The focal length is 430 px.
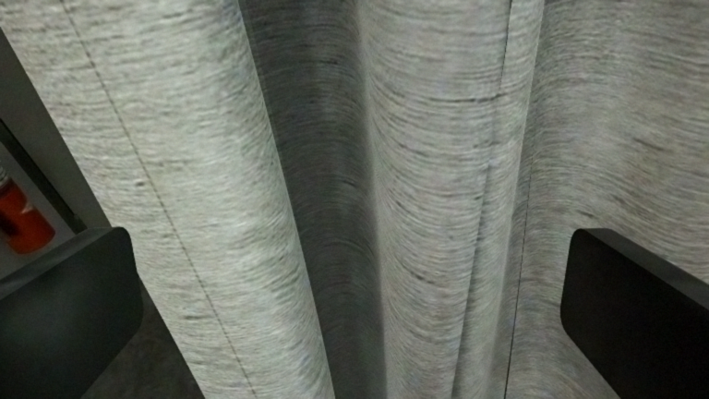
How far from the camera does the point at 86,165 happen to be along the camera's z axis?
179mm

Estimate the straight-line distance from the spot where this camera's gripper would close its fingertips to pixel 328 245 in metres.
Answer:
0.279

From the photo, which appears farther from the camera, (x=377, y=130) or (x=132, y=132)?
(x=377, y=130)

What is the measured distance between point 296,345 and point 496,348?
18.5 centimetres

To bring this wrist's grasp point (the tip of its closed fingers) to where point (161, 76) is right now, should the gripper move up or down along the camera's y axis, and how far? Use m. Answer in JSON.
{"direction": "up", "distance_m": 0.053}

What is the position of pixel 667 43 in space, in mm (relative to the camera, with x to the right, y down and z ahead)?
(140, -69, 191)

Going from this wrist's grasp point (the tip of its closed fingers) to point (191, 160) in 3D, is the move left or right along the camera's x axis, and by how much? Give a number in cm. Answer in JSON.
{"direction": "left", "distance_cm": 6.3}

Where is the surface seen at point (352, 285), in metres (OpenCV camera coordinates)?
(-0.002, 0.081, 0.403)

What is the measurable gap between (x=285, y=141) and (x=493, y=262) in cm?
16.1

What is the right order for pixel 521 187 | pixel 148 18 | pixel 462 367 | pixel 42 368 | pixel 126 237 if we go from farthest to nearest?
pixel 462 367, pixel 521 187, pixel 148 18, pixel 126 237, pixel 42 368

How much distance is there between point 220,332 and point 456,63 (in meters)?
0.176

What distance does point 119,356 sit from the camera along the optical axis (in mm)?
1576

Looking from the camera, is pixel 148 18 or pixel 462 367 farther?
pixel 462 367

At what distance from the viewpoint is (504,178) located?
0.195 meters

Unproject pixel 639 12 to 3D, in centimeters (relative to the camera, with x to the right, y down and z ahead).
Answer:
(13.2, -8.6, 19.8)

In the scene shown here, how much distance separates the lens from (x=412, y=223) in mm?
206

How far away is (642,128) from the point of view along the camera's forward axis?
218 millimetres

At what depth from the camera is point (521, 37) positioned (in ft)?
0.503

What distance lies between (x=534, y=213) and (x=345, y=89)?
0.488 ft

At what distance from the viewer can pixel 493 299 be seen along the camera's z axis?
0.262 m

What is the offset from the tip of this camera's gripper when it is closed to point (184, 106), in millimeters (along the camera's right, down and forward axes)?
(-61, -44, 60)

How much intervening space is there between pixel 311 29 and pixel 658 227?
0.227m

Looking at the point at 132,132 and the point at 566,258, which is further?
the point at 566,258

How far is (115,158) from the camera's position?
170mm

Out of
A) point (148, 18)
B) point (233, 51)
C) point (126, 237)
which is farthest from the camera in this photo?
point (233, 51)

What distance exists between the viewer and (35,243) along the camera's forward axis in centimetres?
140.7

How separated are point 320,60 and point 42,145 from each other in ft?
5.371
